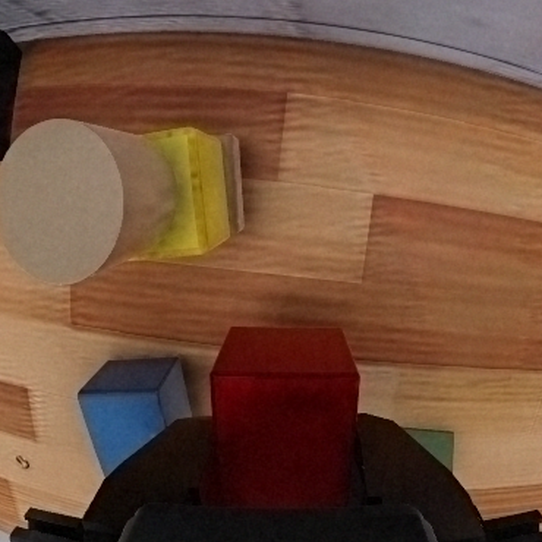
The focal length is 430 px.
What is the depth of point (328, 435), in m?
0.082
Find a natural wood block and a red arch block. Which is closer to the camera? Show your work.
Natural wood block: at (230, 144), depth: about 11.7 cm
Red arch block: at (308, 421), depth: about 8.1 cm
Depths: 8.1 < 11.7
Closer: red arch block
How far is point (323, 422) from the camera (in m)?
0.081
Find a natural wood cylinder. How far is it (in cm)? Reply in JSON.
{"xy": [125, 182], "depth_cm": 6.4}
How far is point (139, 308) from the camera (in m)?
0.144
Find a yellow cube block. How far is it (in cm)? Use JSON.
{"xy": [188, 238], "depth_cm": 9.4}
